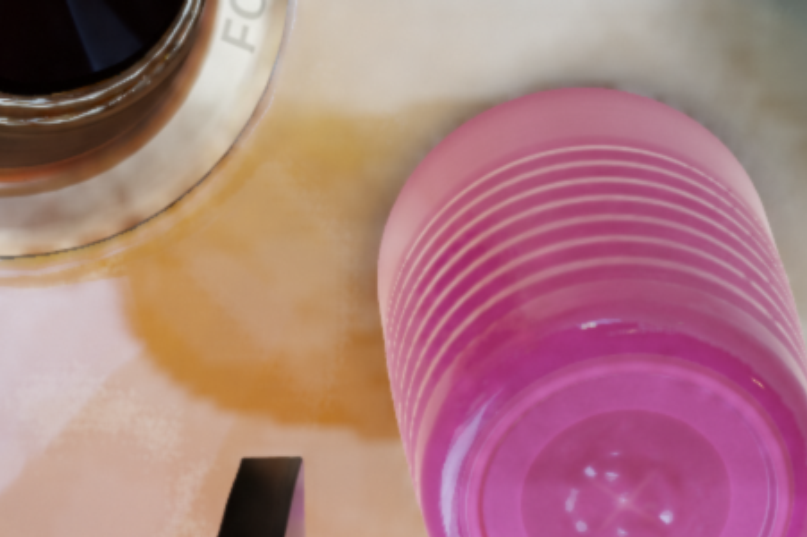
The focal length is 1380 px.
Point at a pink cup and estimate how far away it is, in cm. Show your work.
Position in the image: (584, 244)
Opposite edges: (397, 423), (799, 322)
Size in pixels = sqrt((799 - 397)**2 + (423 - 322)**2) = 414 px
True size ~ 6.1 cm
Distance from the camera = focal length * true size / size in pixels = 1380 * 6.1 / 414 = 20.3 cm
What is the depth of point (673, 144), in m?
0.233
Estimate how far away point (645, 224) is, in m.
0.201
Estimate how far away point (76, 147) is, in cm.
27.3
